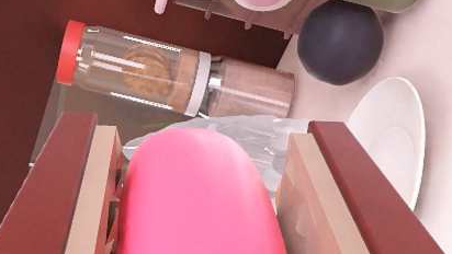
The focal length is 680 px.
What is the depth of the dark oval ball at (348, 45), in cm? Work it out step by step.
True span ≈ 8.0 cm
Edge pixels: (299, 33), (381, 53)
Span in pixels = √((381 - 299)² + (53 - 33)²) = 84 px
Distance from the camera = focal length × true span / span in pixels = 680 × 8.0 / 84 = 64.8 cm
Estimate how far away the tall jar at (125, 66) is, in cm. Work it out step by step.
True span ≈ 16.1 cm
Edge pixels: (77, 54), (194, 83)
Span in pixels = √((194 - 77)² + (83 - 54)²) = 121 px
Distance from the camera = focal length × true span / span in pixels = 680 × 16.1 / 121 = 90.5 cm
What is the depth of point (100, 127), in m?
0.065
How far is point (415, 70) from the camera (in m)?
0.575
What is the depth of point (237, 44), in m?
1.058
